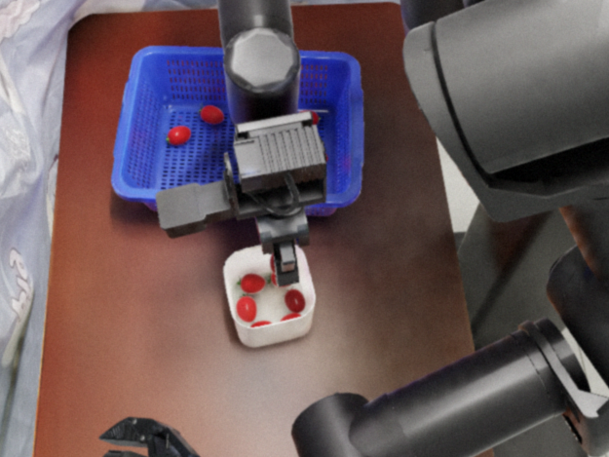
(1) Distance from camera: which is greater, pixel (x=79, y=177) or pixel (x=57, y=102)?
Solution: Pixel (x=57, y=102)
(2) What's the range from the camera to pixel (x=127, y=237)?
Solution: Approximately 113.5 centimetres
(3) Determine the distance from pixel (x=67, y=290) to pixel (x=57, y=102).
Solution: Approximately 42.1 centimetres
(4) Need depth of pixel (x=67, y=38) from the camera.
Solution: Approximately 130.6 centimetres
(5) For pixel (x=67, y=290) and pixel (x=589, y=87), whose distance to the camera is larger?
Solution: Pixel (x=67, y=290)
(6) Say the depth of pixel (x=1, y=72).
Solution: Approximately 102.8 centimetres
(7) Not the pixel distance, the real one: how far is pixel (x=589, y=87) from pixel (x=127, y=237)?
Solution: Approximately 88.9 centimetres
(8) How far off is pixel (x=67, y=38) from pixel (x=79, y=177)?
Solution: Approximately 28.4 centimetres
